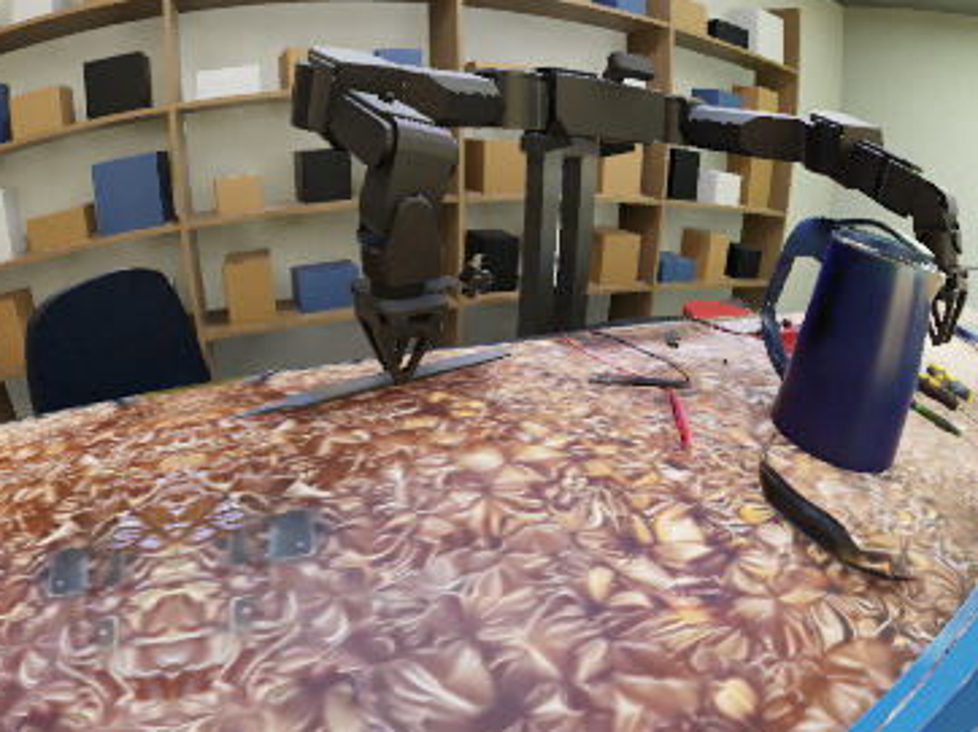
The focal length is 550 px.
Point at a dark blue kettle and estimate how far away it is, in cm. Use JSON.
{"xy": [868, 355], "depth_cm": 38.6}
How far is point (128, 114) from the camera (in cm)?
148.3
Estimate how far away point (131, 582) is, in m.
0.34
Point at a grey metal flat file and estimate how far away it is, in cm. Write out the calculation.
Position in the image: (293, 403)
Edges: (235, 417), (391, 378)
Size in pixels = √((391 - 235)² + (417 - 378)²) = 161 px
Physical size ≈ 16.7 cm
Depth = focal length · physical size / size in pixels = 550 · 16.7 / 161 = 57.0 cm
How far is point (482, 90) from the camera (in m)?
0.72
